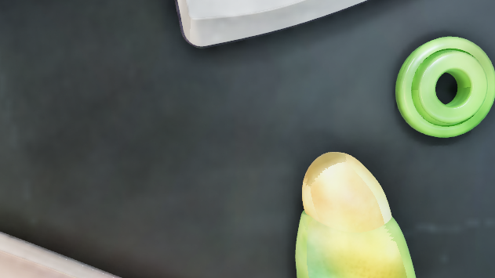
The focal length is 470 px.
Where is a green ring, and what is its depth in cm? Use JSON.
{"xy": [458, 118], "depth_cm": 16.0}
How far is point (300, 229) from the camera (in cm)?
16.1
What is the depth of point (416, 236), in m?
0.183
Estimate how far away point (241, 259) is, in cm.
18.4
